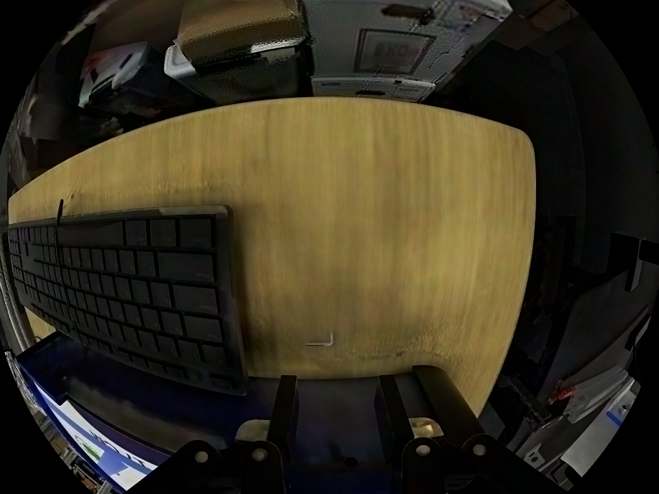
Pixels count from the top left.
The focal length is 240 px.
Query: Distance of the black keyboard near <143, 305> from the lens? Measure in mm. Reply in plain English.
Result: The range from the camera to the black keyboard near <143, 305> is 119 mm.
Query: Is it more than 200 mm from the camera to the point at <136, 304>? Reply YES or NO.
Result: NO.
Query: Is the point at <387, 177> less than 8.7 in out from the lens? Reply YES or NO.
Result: YES.
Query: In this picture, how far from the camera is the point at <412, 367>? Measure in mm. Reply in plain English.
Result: The point at <412, 367> has a depth from the camera of 161 mm.
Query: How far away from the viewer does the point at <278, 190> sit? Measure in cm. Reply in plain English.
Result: In camera coordinates, the point at <278, 190> has a depth of 13.7 cm.
